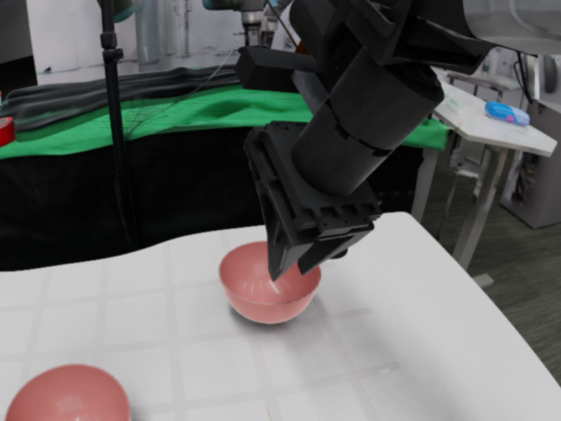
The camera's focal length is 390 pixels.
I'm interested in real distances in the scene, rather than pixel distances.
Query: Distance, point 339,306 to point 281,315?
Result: Around 103 millimetres
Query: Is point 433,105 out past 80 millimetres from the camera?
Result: Yes
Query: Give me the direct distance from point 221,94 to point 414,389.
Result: Around 854 millimetres
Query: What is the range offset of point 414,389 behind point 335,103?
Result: Around 126 millimetres
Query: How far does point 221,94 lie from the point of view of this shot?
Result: Around 992 millimetres
